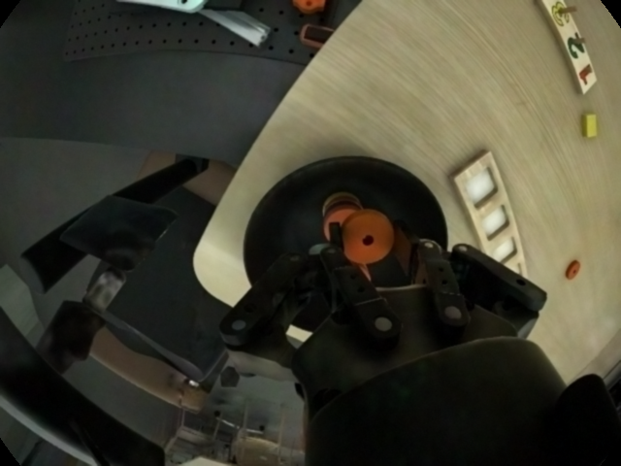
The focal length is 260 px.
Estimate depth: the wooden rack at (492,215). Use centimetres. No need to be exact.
About 24 cm.
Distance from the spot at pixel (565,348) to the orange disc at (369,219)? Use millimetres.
roughly 809 mm
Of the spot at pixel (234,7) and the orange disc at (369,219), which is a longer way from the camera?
It would be the spot at pixel (234,7).
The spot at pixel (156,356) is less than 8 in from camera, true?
No
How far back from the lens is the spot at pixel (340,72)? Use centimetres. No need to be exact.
It's about 19 cm away.
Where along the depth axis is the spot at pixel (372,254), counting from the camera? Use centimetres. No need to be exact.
Approximately 17 cm.
